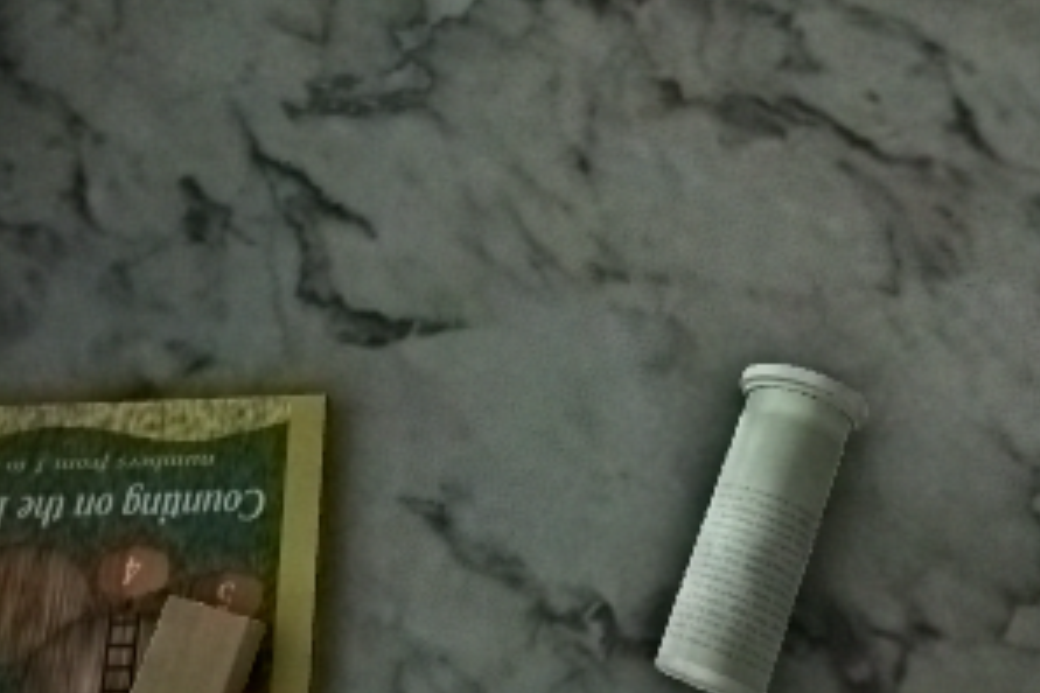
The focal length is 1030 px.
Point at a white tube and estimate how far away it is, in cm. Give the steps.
Pixel: (726, 635)
Edges: (706, 689), (804, 396)
Apparent size = √((804 - 706)² + (689 - 396)²) = 309 px
Physical size ≈ 7.9 cm
Depth = focal length · physical size / apparent size = 1030 · 7.9 / 309 = 26.3 cm
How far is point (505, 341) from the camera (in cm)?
32.2
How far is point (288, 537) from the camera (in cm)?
29.7
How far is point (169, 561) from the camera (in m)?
0.297
